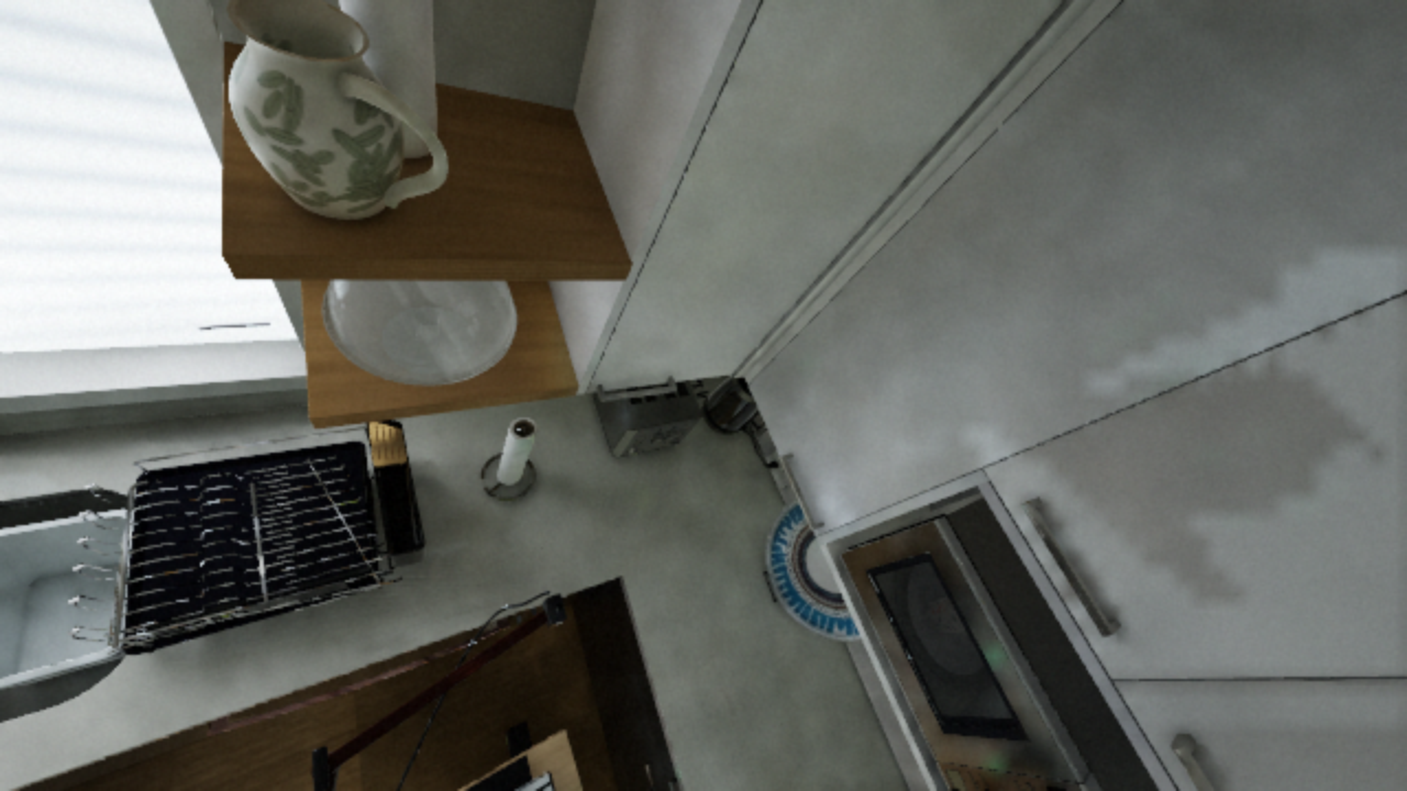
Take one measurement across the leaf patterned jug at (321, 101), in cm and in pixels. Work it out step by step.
True size ≈ 12.7 cm
Opposite edges: (252, 149), (369, 70)
Size in the image = sqrt((369 - 252)^2 + (149 - 70)^2) = 141 px
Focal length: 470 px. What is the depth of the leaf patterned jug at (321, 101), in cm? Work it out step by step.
Depth = focal length * true size / size in the image = 470 * 12.7 / 141 = 42.3 cm
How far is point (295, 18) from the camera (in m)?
0.413
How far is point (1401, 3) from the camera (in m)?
0.379
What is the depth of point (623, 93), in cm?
61.5
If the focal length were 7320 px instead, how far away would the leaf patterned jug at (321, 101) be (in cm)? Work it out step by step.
Depth = focal length * true size / size in the image = 7320 * 12.7 / 141 = 659.3 cm
